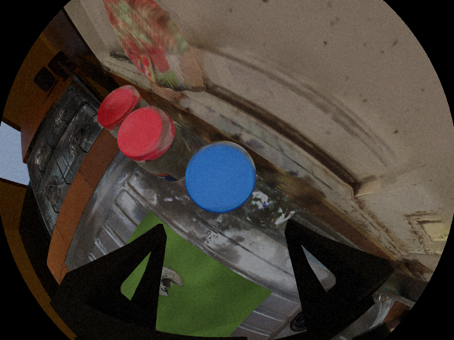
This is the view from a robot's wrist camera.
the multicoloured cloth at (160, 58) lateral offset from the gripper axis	61 millimeters to the left
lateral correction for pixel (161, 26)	50 millimeters to the left
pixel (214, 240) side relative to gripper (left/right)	left
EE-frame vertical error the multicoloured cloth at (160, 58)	133 millimeters up
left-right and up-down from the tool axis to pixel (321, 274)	208 millimeters to the right, then 227 millimeters down
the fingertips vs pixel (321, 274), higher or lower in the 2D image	higher
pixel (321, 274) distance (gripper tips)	312 millimeters
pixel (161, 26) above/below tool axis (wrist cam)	153 millimeters up
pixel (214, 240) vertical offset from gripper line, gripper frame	147 millimeters down
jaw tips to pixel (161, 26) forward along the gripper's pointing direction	45 millimeters
